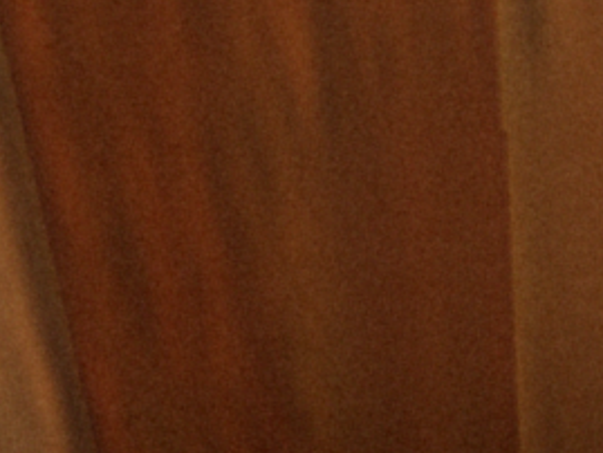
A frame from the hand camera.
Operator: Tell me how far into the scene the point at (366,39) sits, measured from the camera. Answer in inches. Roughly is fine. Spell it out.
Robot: Four inches
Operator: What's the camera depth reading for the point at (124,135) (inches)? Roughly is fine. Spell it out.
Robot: Five inches
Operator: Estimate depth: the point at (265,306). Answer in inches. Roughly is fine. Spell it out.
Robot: Five inches
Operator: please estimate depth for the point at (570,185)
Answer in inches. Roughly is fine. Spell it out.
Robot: Five inches
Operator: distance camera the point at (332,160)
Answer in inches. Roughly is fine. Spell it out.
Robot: Five inches
